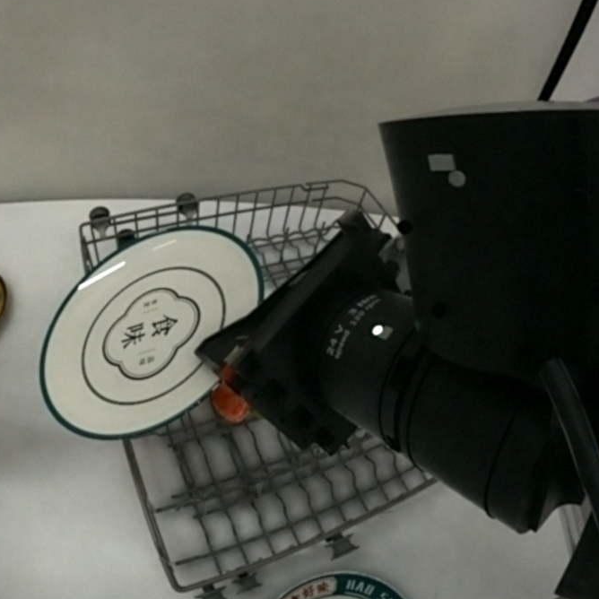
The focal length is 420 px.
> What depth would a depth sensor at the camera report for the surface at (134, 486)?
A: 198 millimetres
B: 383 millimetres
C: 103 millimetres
B: 383 millimetres
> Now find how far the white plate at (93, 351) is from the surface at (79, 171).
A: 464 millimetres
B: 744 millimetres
A: 464 millimetres
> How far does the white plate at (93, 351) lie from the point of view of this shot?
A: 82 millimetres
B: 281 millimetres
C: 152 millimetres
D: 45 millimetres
B: 281 millimetres
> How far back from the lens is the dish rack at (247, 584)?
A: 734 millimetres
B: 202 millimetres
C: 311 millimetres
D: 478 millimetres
C: 311 millimetres
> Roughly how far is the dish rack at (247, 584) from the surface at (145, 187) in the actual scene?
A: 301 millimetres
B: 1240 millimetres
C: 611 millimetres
C: 611 millimetres
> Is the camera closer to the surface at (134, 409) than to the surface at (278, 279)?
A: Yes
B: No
A: Yes
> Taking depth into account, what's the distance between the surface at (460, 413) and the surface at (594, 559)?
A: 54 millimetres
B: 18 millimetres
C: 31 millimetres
A: 54 millimetres
